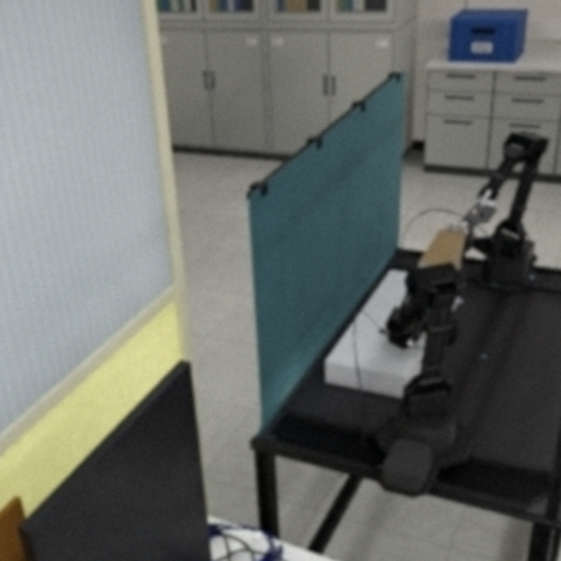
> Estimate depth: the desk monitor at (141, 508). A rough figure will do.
Roughly 1.4 m.
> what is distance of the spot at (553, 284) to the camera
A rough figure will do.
Roughly 2.6 m.
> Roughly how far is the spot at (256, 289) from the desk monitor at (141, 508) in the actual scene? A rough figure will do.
Roughly 0.6 m.
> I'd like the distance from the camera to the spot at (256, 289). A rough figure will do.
Roughly 1.9 m.
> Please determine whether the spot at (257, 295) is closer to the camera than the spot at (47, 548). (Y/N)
N.
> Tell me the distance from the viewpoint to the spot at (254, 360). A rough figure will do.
Roughly 3.7 m.
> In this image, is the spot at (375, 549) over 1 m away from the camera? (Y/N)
Y.
